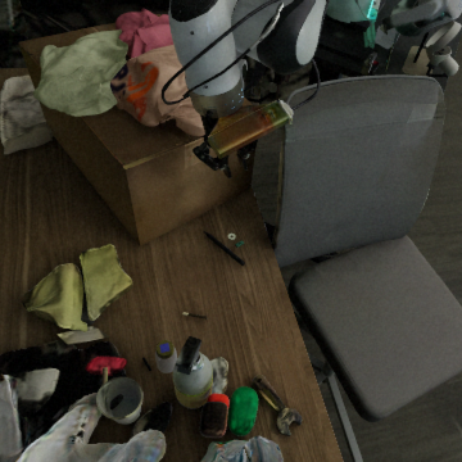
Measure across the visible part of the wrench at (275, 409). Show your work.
Physical size ≈ 10.9 cm
Opposite edges: (251, 383), (289, 424)
Size in the image = sqrt((289 - 251)^2 + (424 - 383)^2) = 56 px
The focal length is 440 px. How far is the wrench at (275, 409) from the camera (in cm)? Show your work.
Depth = focal length * physical size / size in the image = 440 * 10.9 / 56 = 85.6 cm
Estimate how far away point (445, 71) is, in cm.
116.6
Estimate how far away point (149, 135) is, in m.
0.91
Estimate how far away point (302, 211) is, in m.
1.05
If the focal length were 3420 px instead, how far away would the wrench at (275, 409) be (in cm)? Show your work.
Depth = focal length * physical size / size in the image = 3420 * 10.9 / 56 = 665.7 cm
